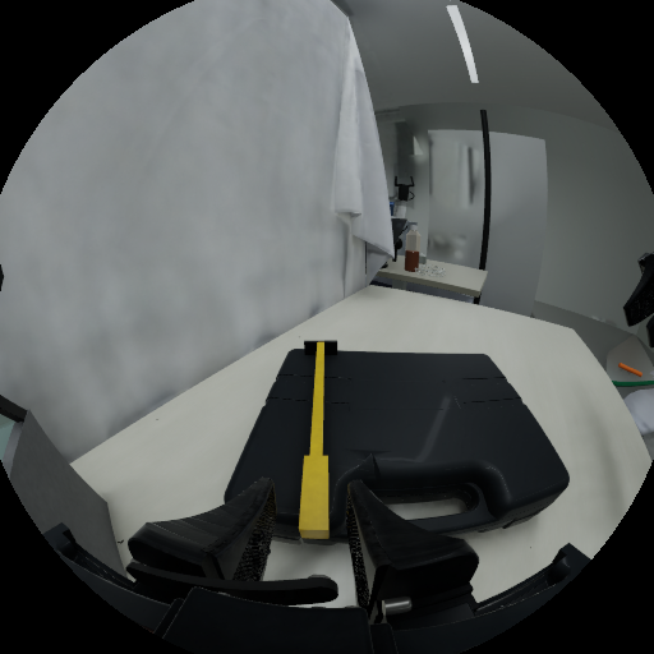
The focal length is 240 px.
What's the camera depth reading for the spot at (217, 84)? Roughly is fine.
From where the picture was taken, the spot at (217, 84) is about 20 centimeters away.
Is distance camera to the spot at (262, 136) smaller than 70 centimeters?
yes
How far away from the viewer does the spot at (64, 401) sit? Roughly is fine.
The distance from the camera to the spot at (64, 401) comes out to 15 centimeters.
Depth of the spot at (197, 440) from the viewer? Roughly is fine.
The distance from the camera to the spot at (197, 440) comes out to 22 centimeters.
Pick the nearer of the spot at (194, 256) and the spot at (263, 190).
Between the spot at (263, 190) and the spot at (194, 256), the nearer to the camera turns out to be the spot at (194, 256).
